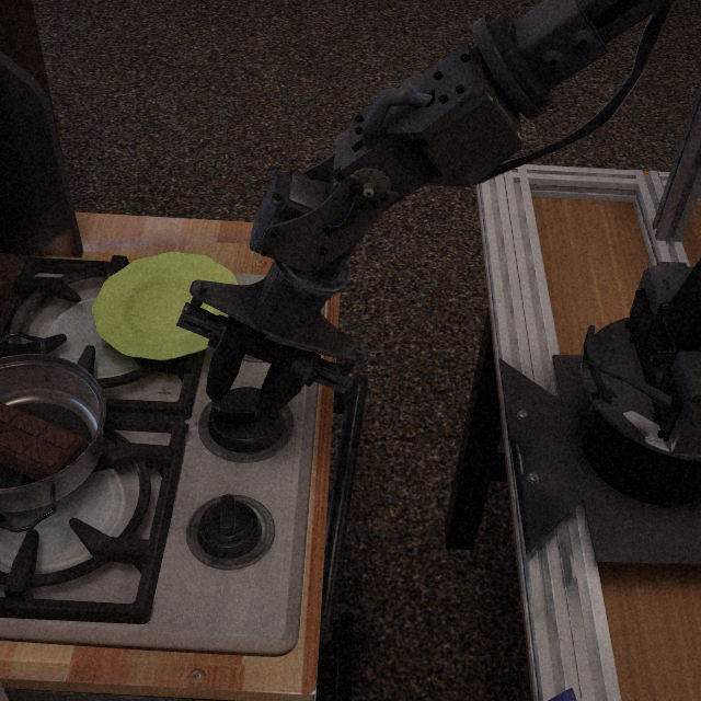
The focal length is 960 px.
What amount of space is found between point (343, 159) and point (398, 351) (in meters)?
0.995

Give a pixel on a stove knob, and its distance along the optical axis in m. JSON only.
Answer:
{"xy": [227, 536], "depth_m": 0.519}

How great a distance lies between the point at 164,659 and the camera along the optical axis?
0.496 meters

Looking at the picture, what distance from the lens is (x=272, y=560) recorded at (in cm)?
52.7

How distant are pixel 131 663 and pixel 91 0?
197.6 cm

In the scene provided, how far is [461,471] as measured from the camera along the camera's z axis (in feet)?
3.497

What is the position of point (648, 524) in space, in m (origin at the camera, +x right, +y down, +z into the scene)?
(0.167, 0.097, 0.536)

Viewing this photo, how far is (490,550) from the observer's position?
46.32 inches

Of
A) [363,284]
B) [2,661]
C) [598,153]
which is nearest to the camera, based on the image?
[2,661]

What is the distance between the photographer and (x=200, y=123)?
1.823m

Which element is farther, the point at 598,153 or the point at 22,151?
the point at 598,153

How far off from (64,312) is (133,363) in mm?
74

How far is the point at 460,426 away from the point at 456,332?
0.187 metres

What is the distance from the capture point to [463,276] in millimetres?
1541

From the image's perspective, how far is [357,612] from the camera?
1.108 m

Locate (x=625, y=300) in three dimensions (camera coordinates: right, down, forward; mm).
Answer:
(206, -37, 714)

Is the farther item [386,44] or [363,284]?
[386,44]

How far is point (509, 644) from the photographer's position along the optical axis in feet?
3.572
